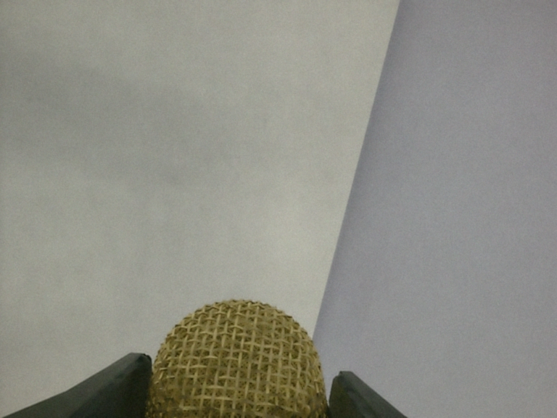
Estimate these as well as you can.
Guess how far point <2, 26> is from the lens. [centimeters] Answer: Roughly 25.8 cm from the viewpoint.
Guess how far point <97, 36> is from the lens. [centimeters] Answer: Roughly 28.7 cm from the viewpoint.
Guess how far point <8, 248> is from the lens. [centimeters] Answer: Roughly 28.8 cm from the viewpoint.
